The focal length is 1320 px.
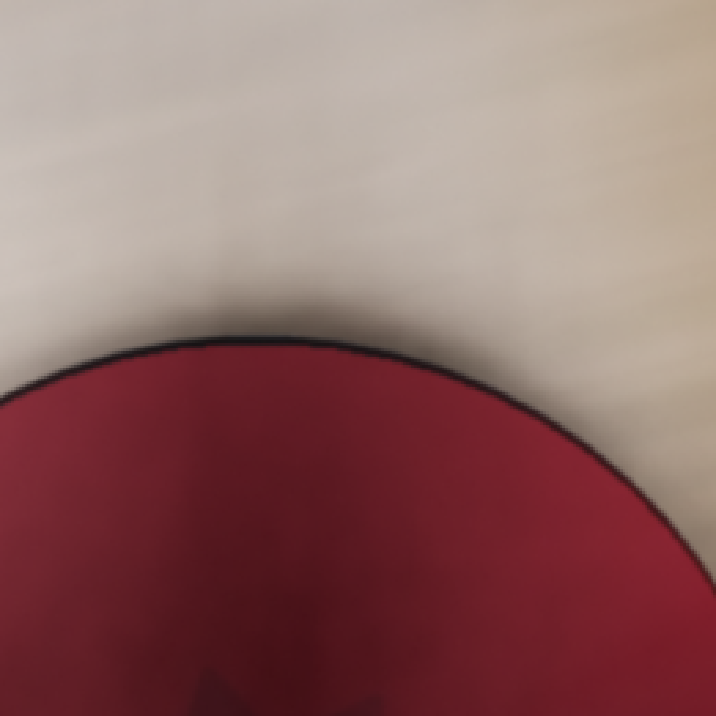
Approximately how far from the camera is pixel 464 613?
107mm

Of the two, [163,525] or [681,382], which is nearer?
[163,525]

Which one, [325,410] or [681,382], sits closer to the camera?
[325,410]

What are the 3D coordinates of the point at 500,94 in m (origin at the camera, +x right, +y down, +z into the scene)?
(0.013, -0.024, 0.122)

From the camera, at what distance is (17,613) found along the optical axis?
10.4 cm

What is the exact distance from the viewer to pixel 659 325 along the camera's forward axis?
0.409ft

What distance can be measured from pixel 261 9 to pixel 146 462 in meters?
0.043

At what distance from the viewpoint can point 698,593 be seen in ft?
0.357

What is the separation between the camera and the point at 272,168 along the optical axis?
0.121m

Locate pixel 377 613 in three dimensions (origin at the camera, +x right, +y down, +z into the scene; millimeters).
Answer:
(2, 21, 106)

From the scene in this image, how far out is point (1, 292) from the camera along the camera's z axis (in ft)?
0.391

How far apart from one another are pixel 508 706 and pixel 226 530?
28mm

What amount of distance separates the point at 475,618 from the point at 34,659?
0.036 m

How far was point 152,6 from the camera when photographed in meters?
0.119

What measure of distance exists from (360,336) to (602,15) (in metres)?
0.036

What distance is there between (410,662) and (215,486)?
0.071 ft

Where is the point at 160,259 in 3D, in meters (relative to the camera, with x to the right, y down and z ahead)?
(-0.018, -0.009, 0.120)

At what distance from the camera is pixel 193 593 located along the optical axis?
10.5 centimetres

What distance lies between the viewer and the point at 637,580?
0.108 metres

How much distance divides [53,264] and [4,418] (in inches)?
0.84
